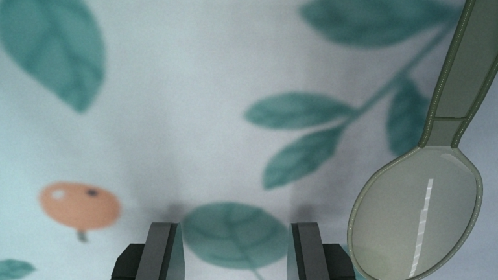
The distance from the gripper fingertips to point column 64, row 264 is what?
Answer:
0.061 m
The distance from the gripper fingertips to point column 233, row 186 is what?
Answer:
0.020 m
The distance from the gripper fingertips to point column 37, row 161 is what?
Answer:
0.055 m
